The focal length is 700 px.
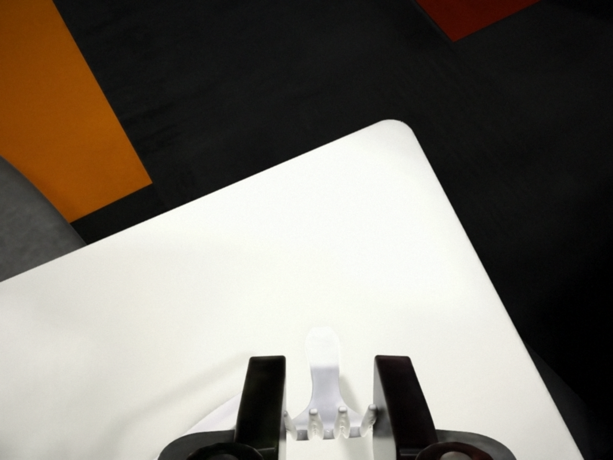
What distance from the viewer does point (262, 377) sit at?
0.130 meters

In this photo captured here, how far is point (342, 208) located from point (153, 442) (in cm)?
15.1

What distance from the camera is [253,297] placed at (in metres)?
0.351

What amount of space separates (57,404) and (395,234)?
7.32 inches

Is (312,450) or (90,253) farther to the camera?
(90,253)

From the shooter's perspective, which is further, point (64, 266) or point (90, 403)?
point (64, 266)

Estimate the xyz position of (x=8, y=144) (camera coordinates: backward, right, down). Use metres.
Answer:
(-1.227, -0.523, -0.150)

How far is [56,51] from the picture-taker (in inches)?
52.12

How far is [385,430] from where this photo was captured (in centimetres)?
12.1

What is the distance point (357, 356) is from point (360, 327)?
0.015 metres

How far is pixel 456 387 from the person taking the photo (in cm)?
32.8

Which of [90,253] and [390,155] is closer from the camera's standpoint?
[90,253]

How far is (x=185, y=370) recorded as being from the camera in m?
0.335

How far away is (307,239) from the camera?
366 millimetres

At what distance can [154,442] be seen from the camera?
0.319m

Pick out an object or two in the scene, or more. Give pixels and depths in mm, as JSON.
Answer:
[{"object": "fork", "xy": [326, 406], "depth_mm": 181}]

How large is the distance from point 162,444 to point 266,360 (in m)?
0.204

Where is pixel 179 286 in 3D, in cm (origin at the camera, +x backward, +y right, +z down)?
(-35.5, -6.5, 2.9)
